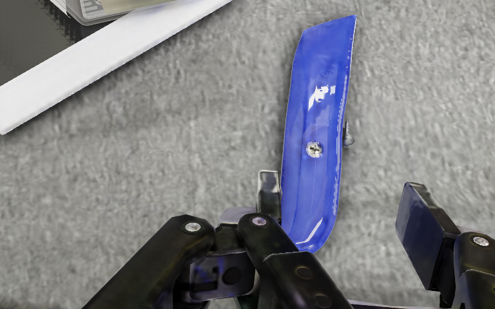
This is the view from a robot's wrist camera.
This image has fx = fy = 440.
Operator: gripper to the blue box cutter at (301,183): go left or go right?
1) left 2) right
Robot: 1
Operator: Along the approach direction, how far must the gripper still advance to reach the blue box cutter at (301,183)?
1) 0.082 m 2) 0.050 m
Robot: 2
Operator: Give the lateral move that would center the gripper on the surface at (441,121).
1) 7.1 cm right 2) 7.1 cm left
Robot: 1
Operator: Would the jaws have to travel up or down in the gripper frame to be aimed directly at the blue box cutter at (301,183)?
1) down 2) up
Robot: 1
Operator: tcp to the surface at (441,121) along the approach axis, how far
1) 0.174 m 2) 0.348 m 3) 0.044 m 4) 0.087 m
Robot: 4
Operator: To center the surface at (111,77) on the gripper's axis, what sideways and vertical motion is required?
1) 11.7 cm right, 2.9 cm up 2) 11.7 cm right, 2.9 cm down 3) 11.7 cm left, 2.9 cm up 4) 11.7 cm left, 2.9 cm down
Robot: 3
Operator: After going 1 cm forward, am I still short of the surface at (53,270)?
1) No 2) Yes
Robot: 2
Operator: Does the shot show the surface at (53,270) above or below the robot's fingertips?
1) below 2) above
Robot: 1
